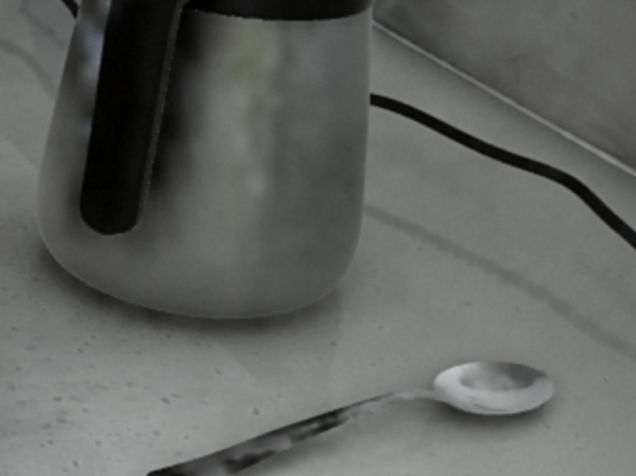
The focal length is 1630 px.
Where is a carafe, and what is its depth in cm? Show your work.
Position in the image: (149, 201)
Opposite edges: (47, 136), (365, 156)
Span in pixels = √((365 - 47)² + (156 - 136)²) = 319 px
Actual span ≈ 14.5 cm
Depth = focal length · actual span / span in pixels = 1630 · 14.5 / 319 = 74.1 cm
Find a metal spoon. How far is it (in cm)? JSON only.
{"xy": [490, 393], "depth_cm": 71.1}
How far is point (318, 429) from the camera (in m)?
0.647
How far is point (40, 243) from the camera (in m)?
0.796
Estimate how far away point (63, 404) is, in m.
0.664
